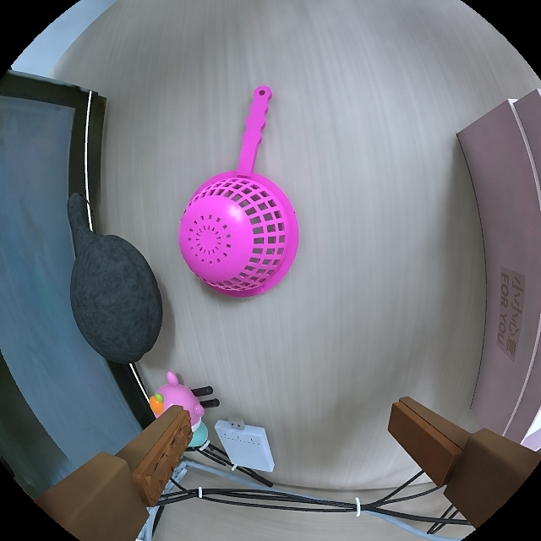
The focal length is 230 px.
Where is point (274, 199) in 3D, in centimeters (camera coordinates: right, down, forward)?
(0.2, -3.7, 11.5)

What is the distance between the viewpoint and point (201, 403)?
6.70 inches

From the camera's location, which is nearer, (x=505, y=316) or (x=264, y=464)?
(x=505, y=316)

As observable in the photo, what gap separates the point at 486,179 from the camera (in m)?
0.07

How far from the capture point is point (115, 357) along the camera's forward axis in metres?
0.12

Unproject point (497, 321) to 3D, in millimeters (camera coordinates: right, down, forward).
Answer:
(133, 30, 83)

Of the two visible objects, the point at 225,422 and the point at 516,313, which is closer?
the point at 516,313

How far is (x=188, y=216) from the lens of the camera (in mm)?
106

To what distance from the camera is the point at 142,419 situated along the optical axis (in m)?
0.18

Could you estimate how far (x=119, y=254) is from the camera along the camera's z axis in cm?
11.1

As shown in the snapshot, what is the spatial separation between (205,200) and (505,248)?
154mm

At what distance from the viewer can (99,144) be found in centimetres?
14.3

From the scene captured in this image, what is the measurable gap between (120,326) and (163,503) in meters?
0.20

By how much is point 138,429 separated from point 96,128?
30.3 cm

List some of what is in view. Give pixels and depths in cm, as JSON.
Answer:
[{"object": "pink toy strainer", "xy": [233, 266], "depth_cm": 10.5}, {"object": "small white box", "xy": [234, 433], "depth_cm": 16.2}]

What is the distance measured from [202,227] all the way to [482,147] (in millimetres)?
147

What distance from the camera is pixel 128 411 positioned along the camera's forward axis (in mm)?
166
